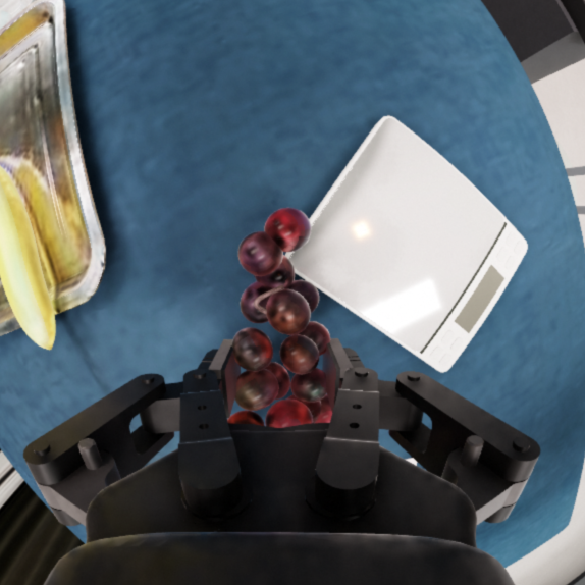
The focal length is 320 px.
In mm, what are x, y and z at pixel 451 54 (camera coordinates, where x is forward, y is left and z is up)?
(155, -108, 160)

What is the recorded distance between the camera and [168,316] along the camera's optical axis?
18.9 centimetres

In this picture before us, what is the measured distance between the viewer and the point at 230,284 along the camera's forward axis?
185 mm

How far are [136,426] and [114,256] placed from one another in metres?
0.127

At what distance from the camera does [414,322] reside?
0.567ft

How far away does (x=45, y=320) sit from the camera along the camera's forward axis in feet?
0.502

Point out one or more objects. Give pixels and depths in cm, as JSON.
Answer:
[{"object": "yellow banana", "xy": [37, 318], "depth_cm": 14.9}, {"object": "white kitchen scale", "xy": [430, 233], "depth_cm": 16.3}]

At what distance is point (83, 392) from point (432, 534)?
0.246 meters

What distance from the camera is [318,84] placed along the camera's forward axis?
0.528 ft

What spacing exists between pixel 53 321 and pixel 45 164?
10.9 cm

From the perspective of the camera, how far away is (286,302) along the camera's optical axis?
0.126 m

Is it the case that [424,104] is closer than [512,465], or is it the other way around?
[512,465]

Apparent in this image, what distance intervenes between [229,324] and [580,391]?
1.085 feet

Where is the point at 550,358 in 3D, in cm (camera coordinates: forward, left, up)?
(20.2, -21.6, -5.5)

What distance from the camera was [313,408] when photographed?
14.4cm

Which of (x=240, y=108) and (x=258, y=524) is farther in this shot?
(x=240, y=108)

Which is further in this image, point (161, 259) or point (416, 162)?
point (161, 259)

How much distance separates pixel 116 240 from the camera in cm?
17.8
